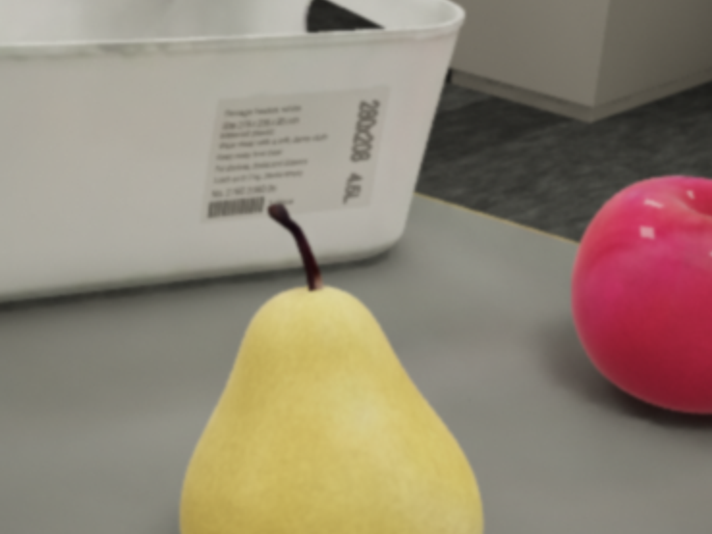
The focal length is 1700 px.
Work out whether point (635,280) or the yellow pear located at (354,471) is the more distant one. -> Point (635,280).
What's the range from the camera to point (577,480) (millimetres)? -> 501 millimeters.
how far away is the red apple located at (655,272) from the camera in this shot
Measure in millimetres. -> 520 millimeters.
Which is further off, point (205,257) or point (85,14)? -> Point (85,14).
From the camera, how far is point (568,459) (millimetres)? -> 513 millimeters.
What is the Euclidean distance between the yellow pear located at (354,471) and the red apple located at (655,272) (millimetres)? -> 175 millimeters.
